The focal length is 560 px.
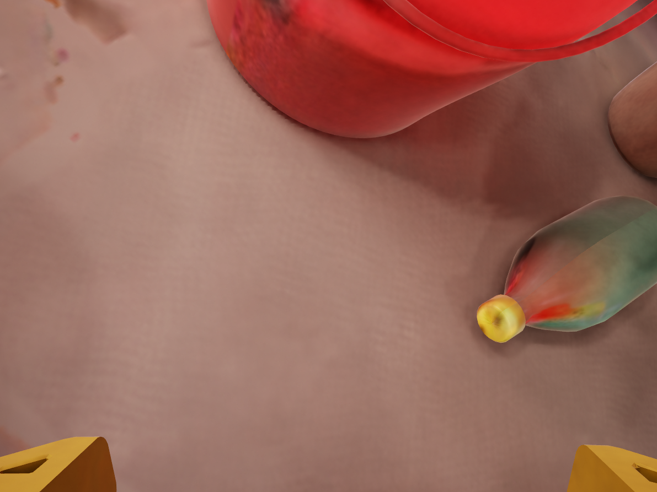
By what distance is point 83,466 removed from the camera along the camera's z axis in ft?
0.27

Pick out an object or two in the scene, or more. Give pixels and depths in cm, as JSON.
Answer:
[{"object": "green bottle", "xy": [567, 279], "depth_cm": 39.9}]

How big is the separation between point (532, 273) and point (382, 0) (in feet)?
0.74

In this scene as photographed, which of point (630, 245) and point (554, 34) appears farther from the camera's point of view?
point (630, 245)

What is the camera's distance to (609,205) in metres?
0.45

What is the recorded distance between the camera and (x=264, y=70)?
1.249 feet

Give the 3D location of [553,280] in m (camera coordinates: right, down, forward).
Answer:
(0.160, 0.025, 0.399)

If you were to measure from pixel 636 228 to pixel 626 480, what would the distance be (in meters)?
0.41

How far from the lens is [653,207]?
0.46 meters

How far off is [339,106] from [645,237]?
257 millimetres

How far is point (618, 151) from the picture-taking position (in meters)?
0.59

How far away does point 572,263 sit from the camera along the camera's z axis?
402mm

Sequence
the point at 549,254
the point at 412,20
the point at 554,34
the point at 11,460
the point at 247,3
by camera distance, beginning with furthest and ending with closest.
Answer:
the point at 549,254 > the point at 247,3 > the point at 554,34 > the point at 412,20 > the point at 11,460

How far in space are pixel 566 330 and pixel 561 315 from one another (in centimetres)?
3.2

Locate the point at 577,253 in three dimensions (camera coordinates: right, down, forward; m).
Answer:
(0.180, 0.006, 0.404)

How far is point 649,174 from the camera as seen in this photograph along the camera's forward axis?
58.7 cm

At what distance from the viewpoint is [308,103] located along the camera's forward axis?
0.39 m

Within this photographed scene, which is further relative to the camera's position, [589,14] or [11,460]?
[589,14]
